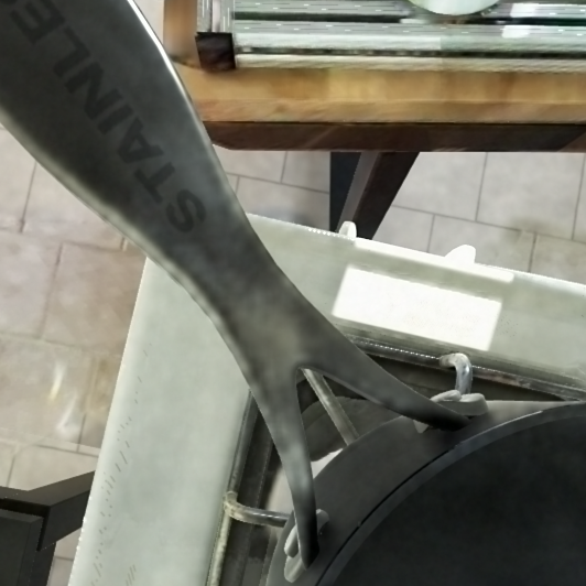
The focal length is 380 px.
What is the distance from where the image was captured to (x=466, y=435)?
8.2 centimetres

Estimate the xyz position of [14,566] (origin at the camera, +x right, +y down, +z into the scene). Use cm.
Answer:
(-28.0, 27.2, 31.1)

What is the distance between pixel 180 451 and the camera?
0.675ft

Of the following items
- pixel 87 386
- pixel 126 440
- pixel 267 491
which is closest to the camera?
pixel 126 440

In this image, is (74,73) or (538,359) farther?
(538,359)

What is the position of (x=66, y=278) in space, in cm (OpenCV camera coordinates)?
(-68.4, -2.2, 117.3)

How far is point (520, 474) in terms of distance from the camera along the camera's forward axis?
152 millimetres

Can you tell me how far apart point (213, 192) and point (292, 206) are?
1.228 meters

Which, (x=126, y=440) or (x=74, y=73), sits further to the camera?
(x=126, y=440)

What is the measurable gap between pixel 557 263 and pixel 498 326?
124.3 cm

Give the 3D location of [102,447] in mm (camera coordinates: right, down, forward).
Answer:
(-108, 88, 194)

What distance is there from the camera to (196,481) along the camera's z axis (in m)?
0.202

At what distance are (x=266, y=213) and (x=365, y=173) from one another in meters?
0.627

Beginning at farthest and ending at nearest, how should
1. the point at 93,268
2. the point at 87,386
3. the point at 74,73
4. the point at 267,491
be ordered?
the point at 93,268, the point at 87,386, the point at 267,491, the point at 74,73

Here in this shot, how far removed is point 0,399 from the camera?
1047mm

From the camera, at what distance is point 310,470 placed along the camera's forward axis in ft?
0.246

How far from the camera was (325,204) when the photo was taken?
1.285m

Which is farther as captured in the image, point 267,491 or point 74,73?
point 267,491

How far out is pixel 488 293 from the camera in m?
0.236

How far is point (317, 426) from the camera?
234mm

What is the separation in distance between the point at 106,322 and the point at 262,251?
1.207 metres

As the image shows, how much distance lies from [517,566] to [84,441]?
3.864 ft

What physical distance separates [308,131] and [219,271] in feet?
1.665
